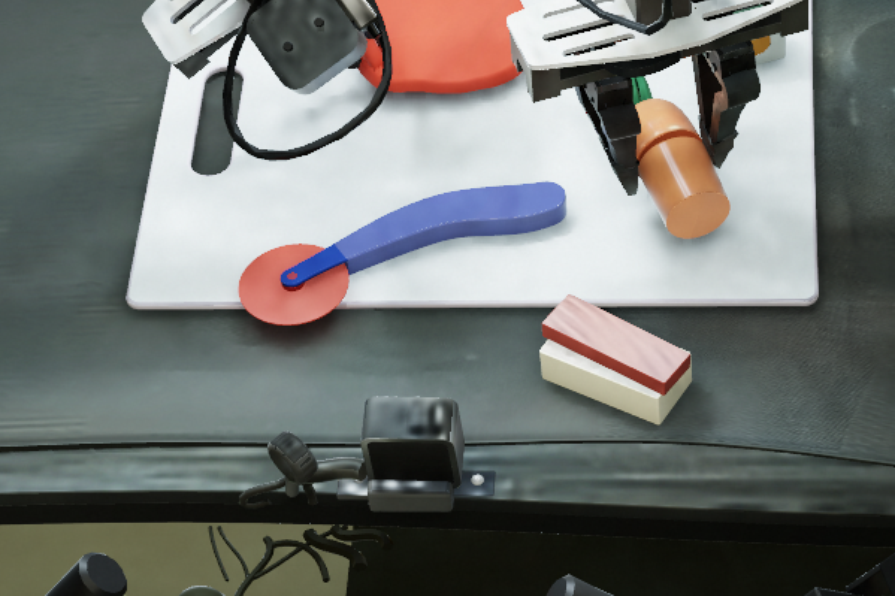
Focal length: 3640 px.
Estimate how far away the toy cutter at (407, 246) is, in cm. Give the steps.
Real span ≈ 18.2 cm
Endpoints: (240, 302), (566, 193)
Span in the image = √((566 - 240)² + (302 - 193)²) = 344 px
Distance from the camera = focal length · real span / span in the image = 3640 · 18.2 / 344 = 192.6 cm
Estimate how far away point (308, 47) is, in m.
1.854
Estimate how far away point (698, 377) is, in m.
1.855
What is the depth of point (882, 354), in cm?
185.3
